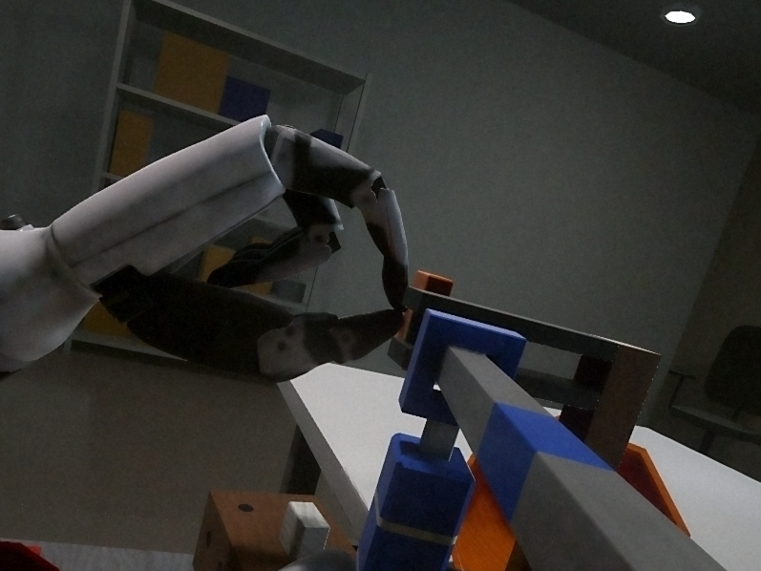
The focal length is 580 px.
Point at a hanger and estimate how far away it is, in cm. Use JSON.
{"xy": [411, 541], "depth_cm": 11.9}
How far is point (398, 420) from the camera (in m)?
0.625
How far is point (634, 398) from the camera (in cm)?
18.0
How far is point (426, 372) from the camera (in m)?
0.115
